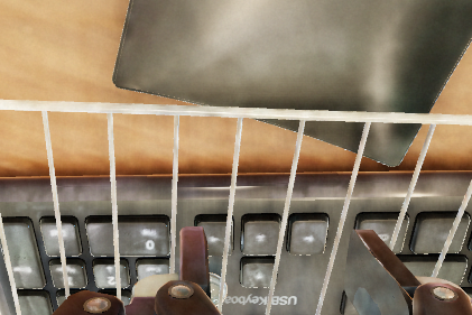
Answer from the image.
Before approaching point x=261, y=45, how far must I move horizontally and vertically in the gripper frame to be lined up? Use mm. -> The gripper should go 3 mm to the left and 62 mm up.
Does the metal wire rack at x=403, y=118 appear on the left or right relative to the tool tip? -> The answer is right.
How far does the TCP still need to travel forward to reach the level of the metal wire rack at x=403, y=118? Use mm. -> 8 mm.
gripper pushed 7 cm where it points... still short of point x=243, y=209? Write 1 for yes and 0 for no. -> 0
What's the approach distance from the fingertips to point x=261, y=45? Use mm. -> Point x=261, y=45: 20 mm.
